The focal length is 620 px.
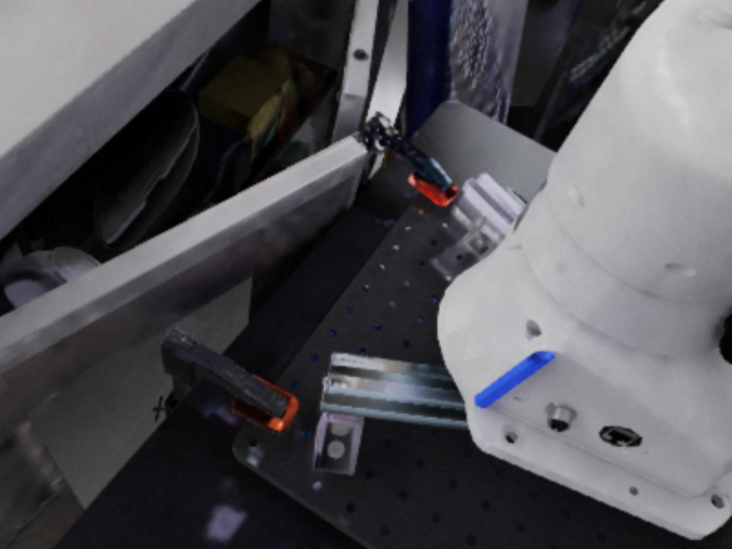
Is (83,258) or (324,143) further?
(324,143)

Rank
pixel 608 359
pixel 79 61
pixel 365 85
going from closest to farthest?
pixel 608 359 < pixel 79 61 < pixel 365 85

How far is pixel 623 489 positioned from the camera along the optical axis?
14.99 inches

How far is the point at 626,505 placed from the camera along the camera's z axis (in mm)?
378

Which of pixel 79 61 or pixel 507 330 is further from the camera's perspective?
pixel 79 61

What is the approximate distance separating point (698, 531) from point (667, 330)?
5.91 inches

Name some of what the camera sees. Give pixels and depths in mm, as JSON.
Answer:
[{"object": "olive box", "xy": [262, 108], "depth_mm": 838}]

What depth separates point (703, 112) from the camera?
241 mm

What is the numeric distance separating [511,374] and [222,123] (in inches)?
24.56

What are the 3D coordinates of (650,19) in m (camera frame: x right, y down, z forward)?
(0.121, -0.109, 0.271)

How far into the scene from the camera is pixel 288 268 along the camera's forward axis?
1.851 ft

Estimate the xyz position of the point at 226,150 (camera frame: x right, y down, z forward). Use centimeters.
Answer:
(-18.2, -16.0, 80.3)

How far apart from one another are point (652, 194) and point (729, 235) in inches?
1.34

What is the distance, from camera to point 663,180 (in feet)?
0.841

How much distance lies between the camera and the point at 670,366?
0.328 metres

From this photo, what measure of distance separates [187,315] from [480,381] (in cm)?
23.9

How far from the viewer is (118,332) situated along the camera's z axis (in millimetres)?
433

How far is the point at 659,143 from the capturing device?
252mm
